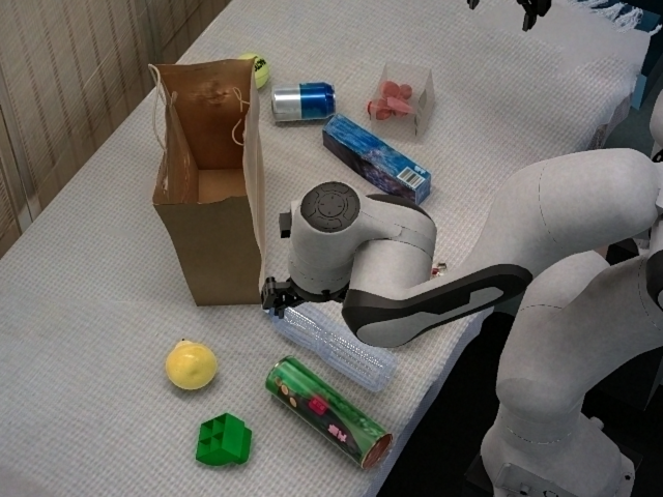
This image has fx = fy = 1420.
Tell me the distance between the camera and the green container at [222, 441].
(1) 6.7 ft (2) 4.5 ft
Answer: 1
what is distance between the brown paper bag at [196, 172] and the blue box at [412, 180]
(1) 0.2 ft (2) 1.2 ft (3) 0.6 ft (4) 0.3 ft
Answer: 2
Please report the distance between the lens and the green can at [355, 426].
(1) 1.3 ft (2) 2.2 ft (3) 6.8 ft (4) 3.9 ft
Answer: 3
